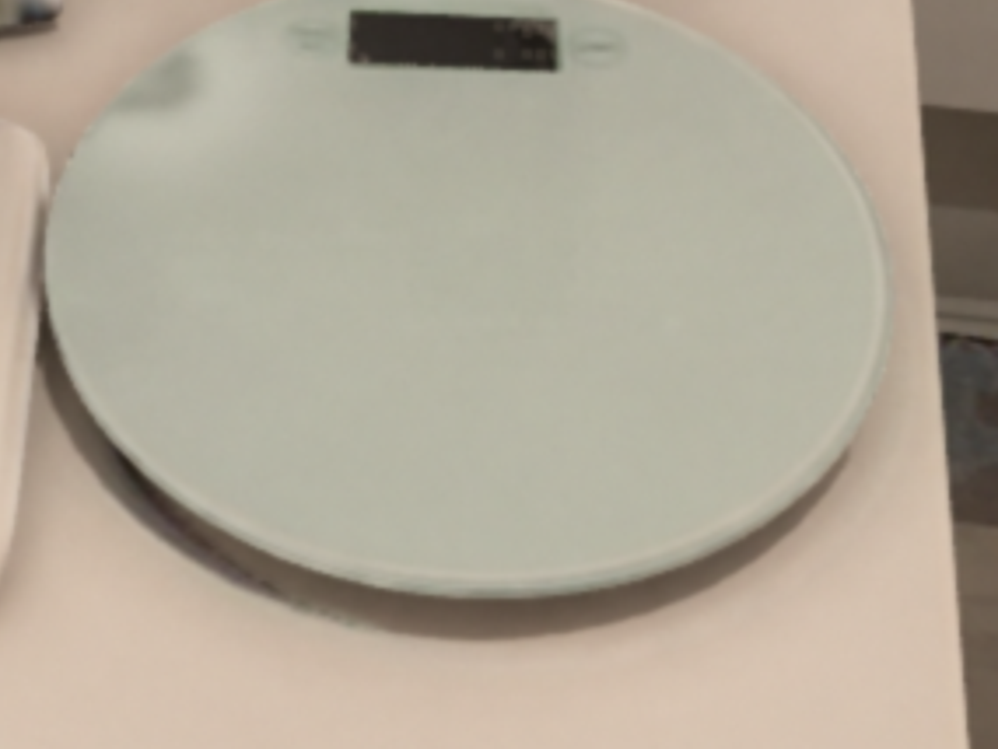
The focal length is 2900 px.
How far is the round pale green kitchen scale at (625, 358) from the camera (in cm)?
63.7
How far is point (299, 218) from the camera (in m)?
0.651
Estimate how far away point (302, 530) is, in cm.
59.4
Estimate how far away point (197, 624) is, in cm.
60.1
